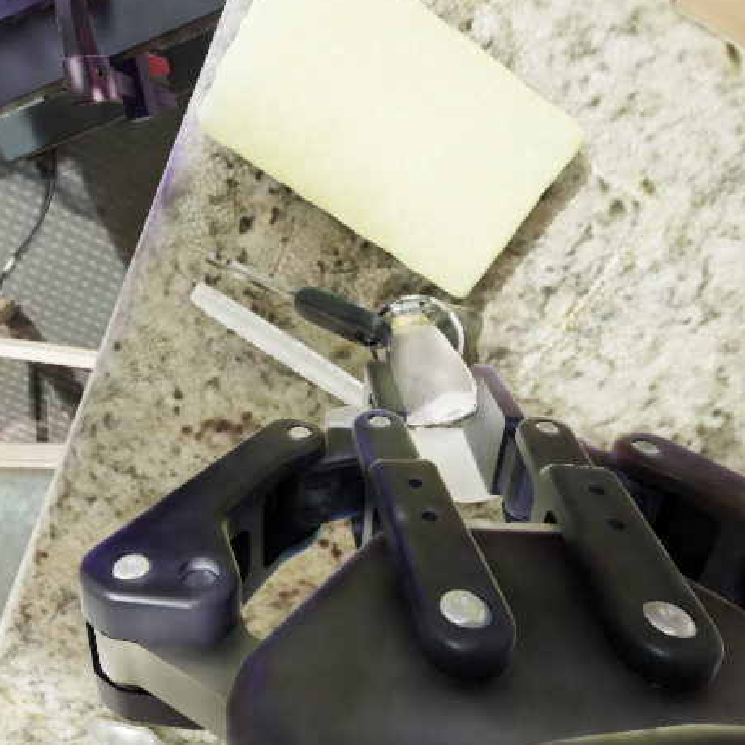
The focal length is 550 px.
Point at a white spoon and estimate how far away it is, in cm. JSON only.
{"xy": [292, 356], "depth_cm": 23.5}
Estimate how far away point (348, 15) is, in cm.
17.1
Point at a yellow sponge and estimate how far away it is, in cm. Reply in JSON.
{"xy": [343, 137], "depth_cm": 18.5}
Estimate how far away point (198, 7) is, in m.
0.383
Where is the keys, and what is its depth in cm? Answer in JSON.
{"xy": [424, 348], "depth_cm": 16.4}
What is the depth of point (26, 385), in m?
1.312
